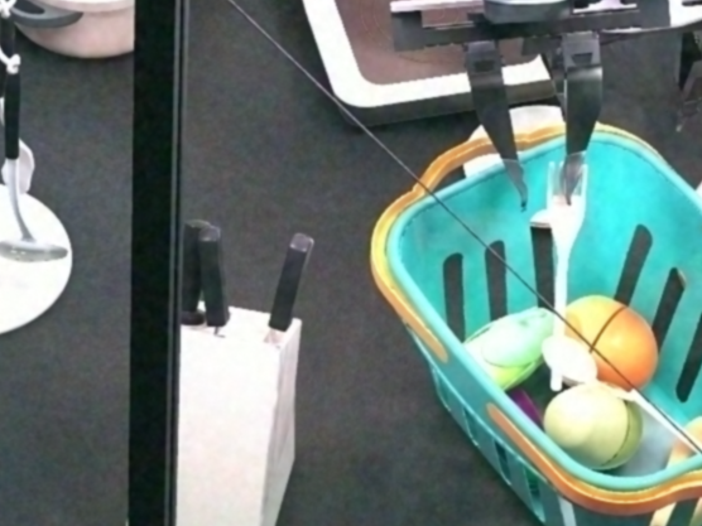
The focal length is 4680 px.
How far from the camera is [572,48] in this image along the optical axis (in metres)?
2.501

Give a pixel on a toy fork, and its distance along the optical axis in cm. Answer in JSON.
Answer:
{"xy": [563, 237], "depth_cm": 253.7}

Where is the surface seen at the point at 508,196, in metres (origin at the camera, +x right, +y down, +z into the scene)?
(0.089, -0.038, 2.653)

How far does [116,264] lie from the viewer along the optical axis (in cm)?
275.3

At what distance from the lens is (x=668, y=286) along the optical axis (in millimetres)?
2756

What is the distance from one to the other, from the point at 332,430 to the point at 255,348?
0.152 m

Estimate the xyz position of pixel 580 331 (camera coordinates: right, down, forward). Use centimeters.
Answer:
(13.0, 3.9, 265.8)

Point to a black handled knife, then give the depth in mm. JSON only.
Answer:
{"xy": [208, 256], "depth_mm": 2523}

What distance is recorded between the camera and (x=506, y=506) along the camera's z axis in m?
2.639

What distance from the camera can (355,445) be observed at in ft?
8.743

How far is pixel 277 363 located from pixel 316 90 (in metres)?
0.359

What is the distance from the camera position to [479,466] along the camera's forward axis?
2658mm

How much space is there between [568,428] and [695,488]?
137 millimetres

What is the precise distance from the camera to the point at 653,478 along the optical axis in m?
2.489

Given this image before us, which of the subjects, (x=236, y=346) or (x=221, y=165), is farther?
(x=221, y=165)

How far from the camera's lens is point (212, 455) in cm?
255.3

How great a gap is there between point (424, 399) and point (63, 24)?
33.7 cm

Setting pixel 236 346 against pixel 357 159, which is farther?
pixel 357 159
